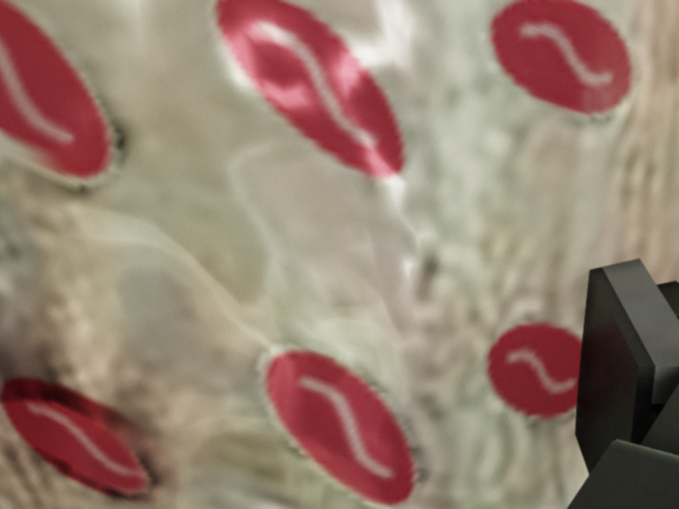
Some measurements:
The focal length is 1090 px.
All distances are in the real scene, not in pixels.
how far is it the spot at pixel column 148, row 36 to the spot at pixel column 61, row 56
0.8 centimeters

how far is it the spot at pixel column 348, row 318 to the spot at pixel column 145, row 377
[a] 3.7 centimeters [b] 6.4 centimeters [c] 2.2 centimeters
[c]

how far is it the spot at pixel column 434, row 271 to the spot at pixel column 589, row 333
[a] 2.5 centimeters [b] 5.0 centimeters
[a]

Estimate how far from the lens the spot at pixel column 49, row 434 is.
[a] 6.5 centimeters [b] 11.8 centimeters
[b]

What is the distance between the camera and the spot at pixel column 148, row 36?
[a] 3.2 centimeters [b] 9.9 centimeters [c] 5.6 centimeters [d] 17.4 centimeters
[b]

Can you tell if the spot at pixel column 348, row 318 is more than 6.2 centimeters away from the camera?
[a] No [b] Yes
[b]

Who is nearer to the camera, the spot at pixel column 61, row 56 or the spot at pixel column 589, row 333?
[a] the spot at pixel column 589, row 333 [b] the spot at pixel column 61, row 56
[b]

